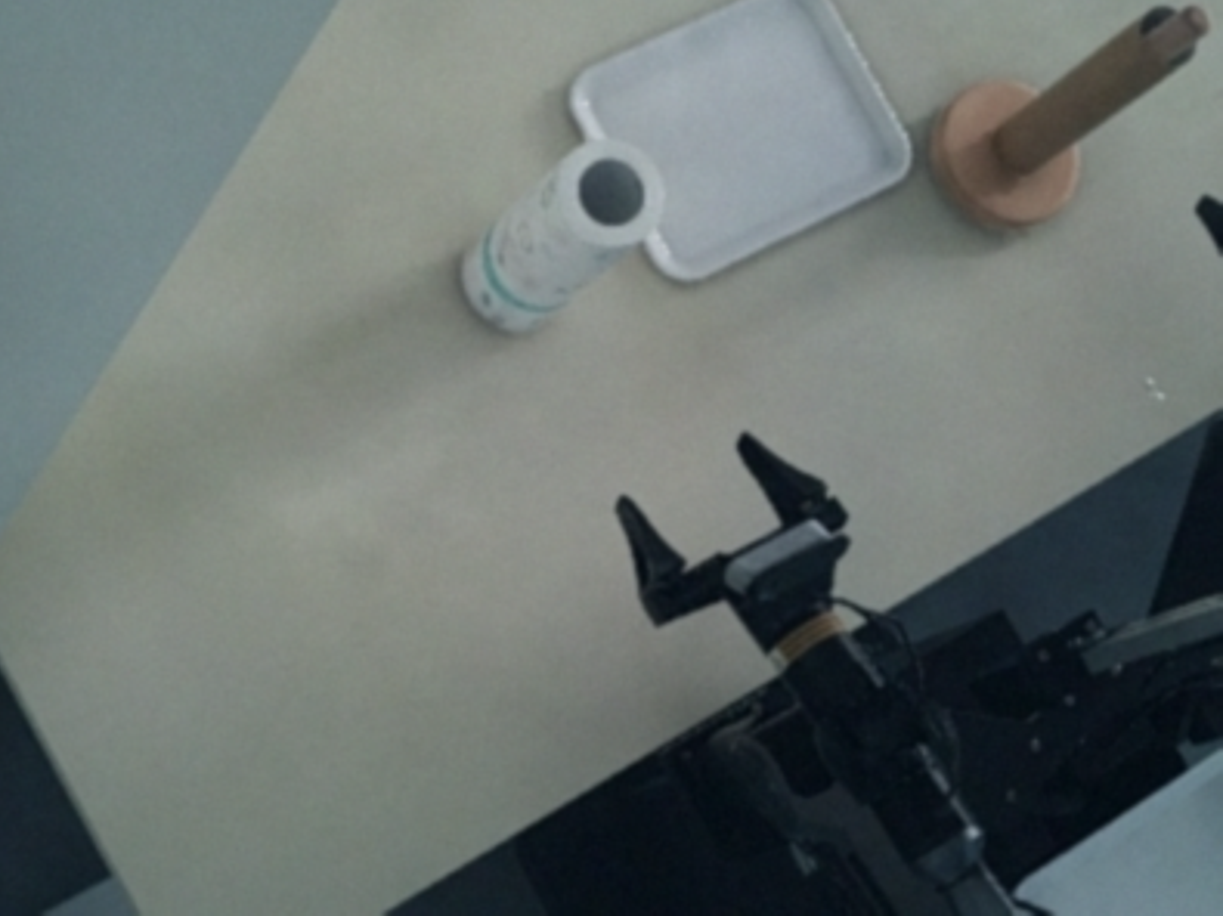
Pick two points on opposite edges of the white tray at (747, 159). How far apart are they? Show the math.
Actual size ≈ 19.7 cm
Edge pixels: (688, 22), (792, 233)
Size in pixels = √((792 - 688)² + (233 - 22)²) = 235 px
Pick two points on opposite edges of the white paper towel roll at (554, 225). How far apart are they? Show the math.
Actual size ≈ 8.0 cm
Edge pixels: (526, 192), (598, 275)
Size in pixels = √((598 - 526)² + (275 - 192)²) = 110 px
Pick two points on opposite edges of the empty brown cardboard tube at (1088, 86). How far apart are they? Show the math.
Actual size ≈ 4.9 cm
Edge pixels: (1074, 68), (1112, 117)
Size in pixels = √((1112 - 1074)² + (117 - 68)²) = 62 px
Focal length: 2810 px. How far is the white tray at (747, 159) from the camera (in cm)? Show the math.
Depth = focal length · actual size / size in pixels = 2810 · 19.7 / 235 = 235.6 cm
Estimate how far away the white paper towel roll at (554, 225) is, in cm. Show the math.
Depth = focal length · actual size / size in pixels = 2810 · 8.0 / 110 = 204.4 cm
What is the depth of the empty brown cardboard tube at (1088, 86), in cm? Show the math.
Depth = focal length · actual size / size in pixels = 2810 · 4.9 / 62 = 222.1 cm
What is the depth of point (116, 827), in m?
2.03
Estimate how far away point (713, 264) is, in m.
2.27
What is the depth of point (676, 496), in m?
2.22
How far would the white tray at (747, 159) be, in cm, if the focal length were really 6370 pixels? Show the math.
Depth = focal length · actual size / size in pixels = 6370 · 19.7 / 235 = 534.0 cm
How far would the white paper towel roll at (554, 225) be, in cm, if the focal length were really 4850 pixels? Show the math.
Depth = focal length · actual size / size in pixels = 4850 · 8.0 / 110 = 352.7 cm
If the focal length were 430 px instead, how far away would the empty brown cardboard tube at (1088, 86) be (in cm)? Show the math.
Depth = focal length · actual size / size in pixels = 430 · 4.9 / 62 = 34.0 cm
